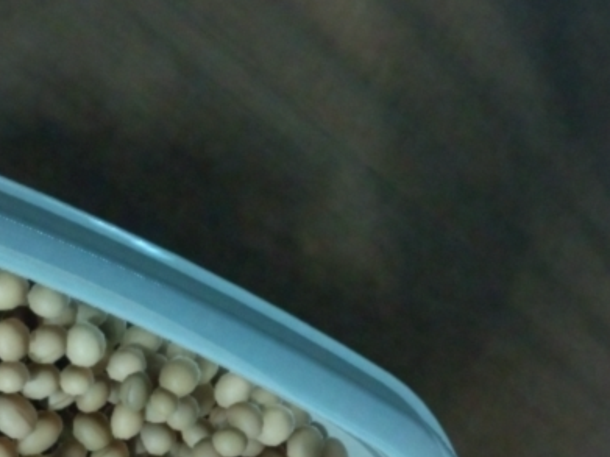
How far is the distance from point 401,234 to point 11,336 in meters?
0.10

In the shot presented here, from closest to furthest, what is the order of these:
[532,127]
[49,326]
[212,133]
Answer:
1. [49,326]
2. [212,133]
3. [532,127]

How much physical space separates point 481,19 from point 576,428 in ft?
0.40

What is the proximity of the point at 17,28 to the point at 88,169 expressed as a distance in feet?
0.12

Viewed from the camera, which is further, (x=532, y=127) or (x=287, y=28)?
(x=532, y=127)

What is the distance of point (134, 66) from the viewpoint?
0.525 feet

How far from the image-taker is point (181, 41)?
16.2cm

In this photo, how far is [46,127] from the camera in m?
0.16

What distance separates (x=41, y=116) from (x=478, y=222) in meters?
0.12

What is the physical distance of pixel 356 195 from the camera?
0.18 metres

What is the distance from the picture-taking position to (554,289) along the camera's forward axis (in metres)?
0.20

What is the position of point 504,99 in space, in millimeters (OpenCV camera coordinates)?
(54, -35, 187)

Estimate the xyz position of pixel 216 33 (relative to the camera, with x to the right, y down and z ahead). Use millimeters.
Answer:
(-22, -47, 164)

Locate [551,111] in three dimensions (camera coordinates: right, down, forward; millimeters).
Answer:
(67, -32, 191)

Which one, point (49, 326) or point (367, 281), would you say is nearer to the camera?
point (49, 326)

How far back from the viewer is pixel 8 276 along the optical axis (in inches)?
4.34

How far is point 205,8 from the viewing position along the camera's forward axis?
163mm

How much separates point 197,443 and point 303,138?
8.0 centimetres

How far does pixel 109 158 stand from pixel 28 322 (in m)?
0.05

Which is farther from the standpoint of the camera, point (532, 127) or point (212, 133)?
point (532, 127)

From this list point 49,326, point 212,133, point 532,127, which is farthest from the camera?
point 532,127

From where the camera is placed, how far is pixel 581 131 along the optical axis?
0.19 metres

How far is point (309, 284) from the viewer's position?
0.18 metres
